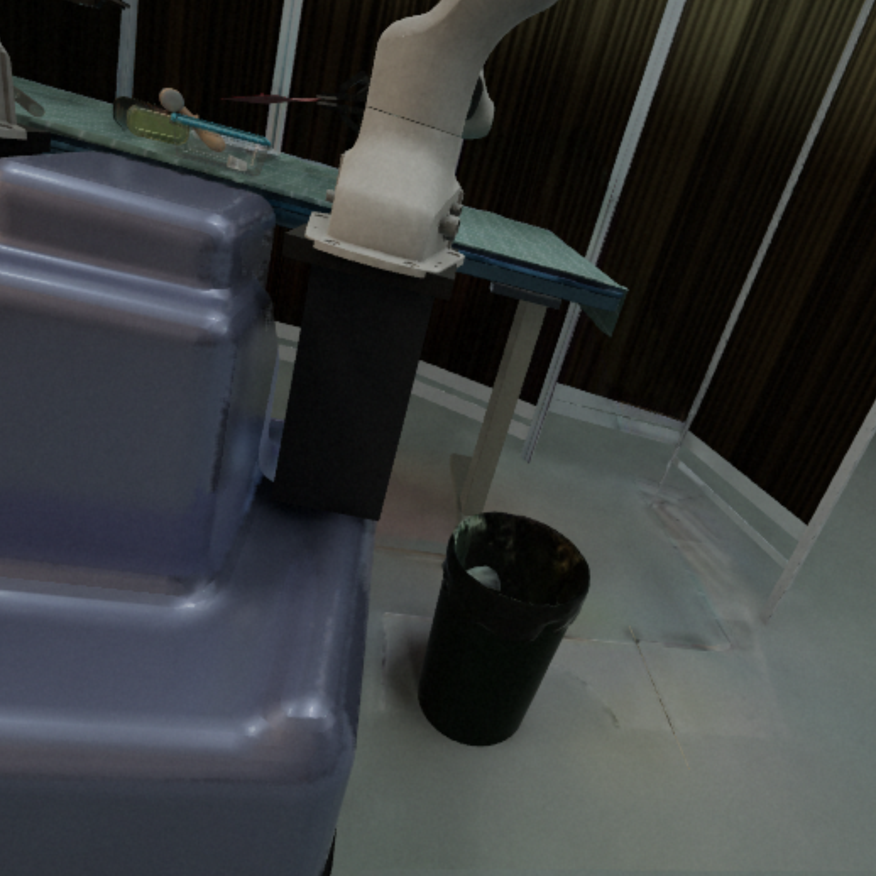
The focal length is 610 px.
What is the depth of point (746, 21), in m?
1.531
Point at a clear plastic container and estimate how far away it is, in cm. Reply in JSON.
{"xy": [240, 161], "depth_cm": 97.6}
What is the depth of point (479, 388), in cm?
200.3
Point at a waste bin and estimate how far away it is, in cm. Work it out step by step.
Position in the image: (492, 687)
Edges: (434, 613), (557, 648)
Apparent span = sqrt((557 - 434)^2 + (648 - 613)^2) = 128 px
Physical span: about 20.3 cm
Distance = focal length * physical span / apparent span = 610 * 20.3 / 128 = 96.7 cm
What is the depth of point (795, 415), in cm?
153.2
